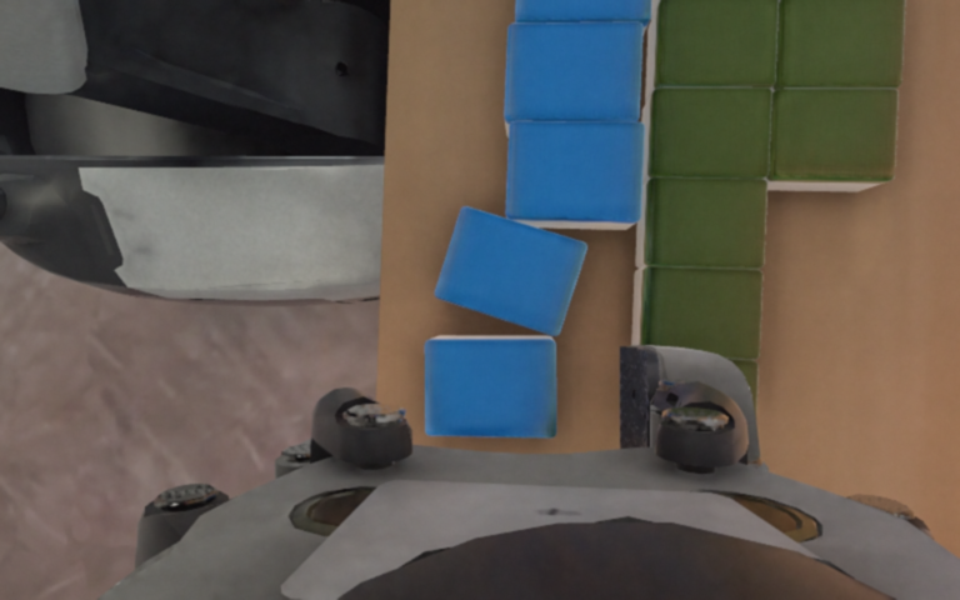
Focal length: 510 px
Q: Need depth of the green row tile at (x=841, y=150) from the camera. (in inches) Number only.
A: 6.2
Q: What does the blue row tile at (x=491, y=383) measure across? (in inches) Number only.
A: 1.7
